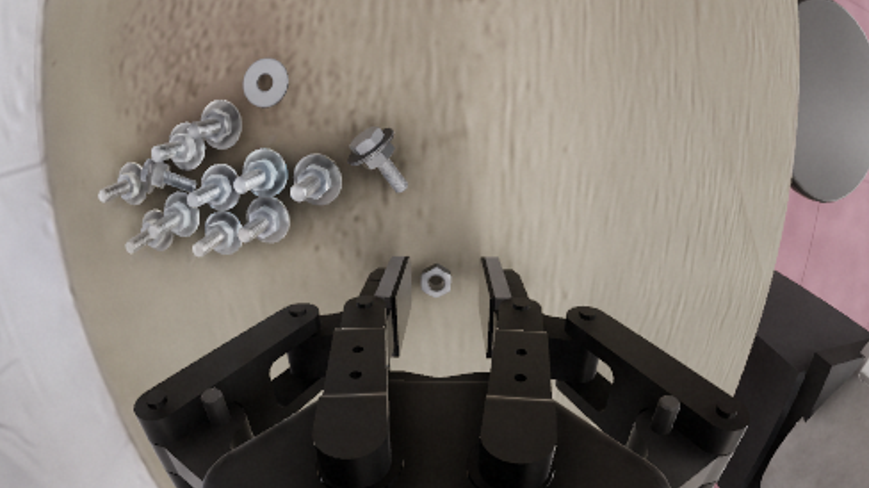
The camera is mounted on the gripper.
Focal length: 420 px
Operator: How far forward must the end effector still travel before its fingertips come level with the loose washer at pixel column 253, row 70?
Robot: 1.8cm
Operator: Does the loose washer at pixel column 253, row 70 appear on the right-hand side relative to the gripper?
Robot: no
Operator: left or right of the jaws: the point at column 693, row 351
Robot: right
Operator: How far apart are the fingertips and the point at column 308, row 278?
Robot: 6.3cm
